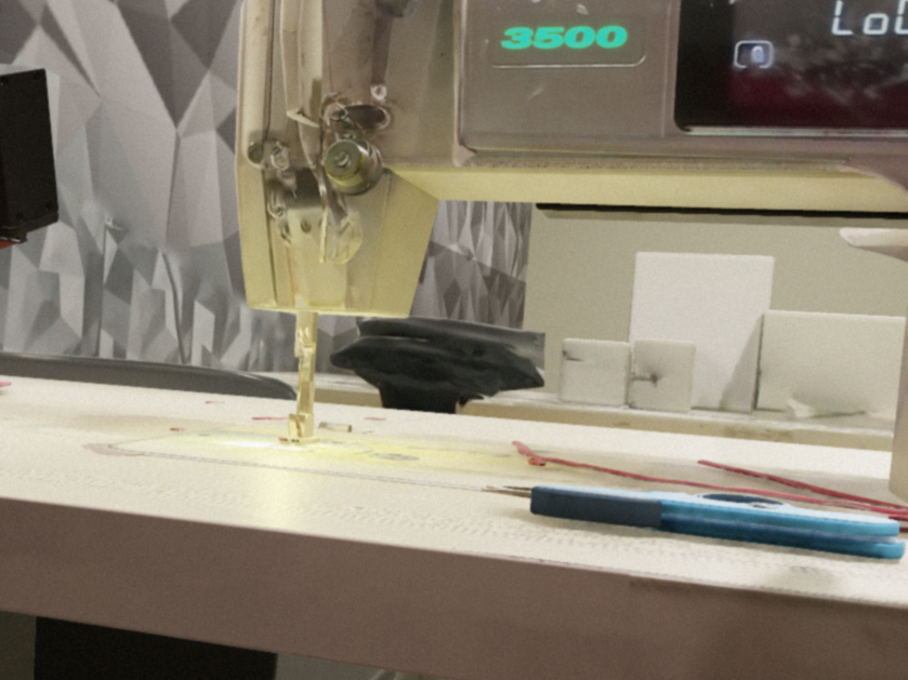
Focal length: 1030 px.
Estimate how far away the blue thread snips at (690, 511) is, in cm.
31.2
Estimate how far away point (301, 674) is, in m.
1.21
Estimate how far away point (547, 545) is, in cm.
29.3
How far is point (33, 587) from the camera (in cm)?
31.4
